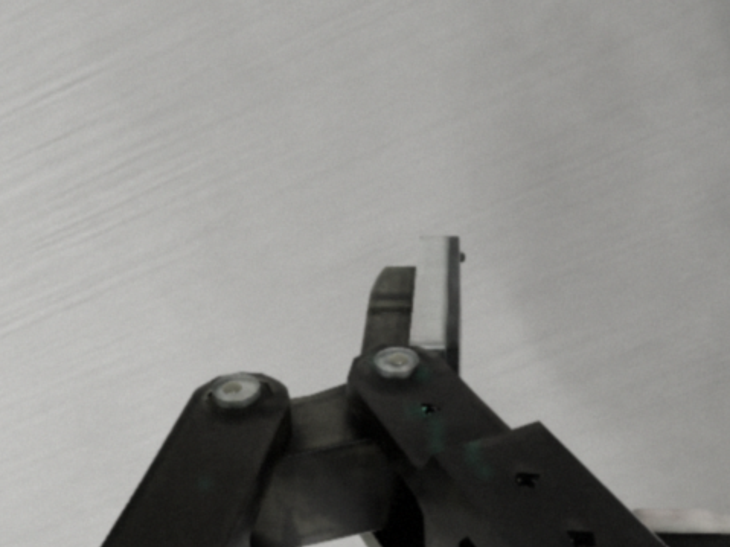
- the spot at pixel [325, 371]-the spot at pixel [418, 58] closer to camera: spot at pixel [418, 58]
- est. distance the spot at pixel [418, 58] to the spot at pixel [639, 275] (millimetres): 103
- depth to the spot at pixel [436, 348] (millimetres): 125
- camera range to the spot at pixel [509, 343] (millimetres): 337
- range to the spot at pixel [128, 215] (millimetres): 324
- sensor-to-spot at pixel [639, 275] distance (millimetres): 324
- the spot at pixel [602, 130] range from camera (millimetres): 304
